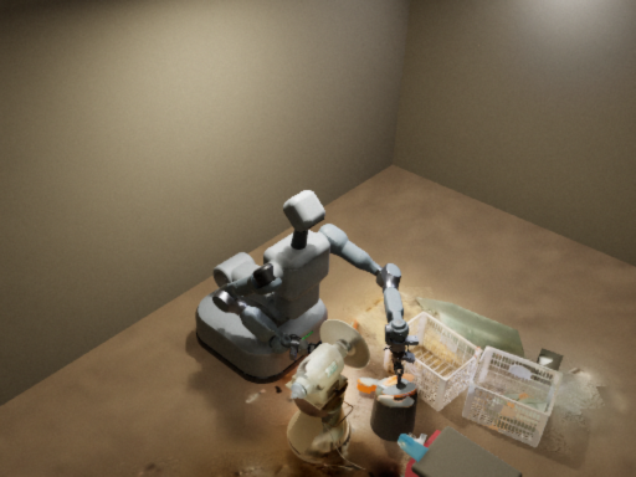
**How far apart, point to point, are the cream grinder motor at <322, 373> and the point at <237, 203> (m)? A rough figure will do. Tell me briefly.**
roughly 1.5 meters

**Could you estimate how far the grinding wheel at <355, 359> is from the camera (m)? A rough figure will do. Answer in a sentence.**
It's about 2.9 meters away.

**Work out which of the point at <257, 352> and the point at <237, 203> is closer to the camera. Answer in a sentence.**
The point at <257, 352> is closer.

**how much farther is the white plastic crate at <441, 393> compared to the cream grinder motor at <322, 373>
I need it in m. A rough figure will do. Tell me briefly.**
About 0.4 meters further away.

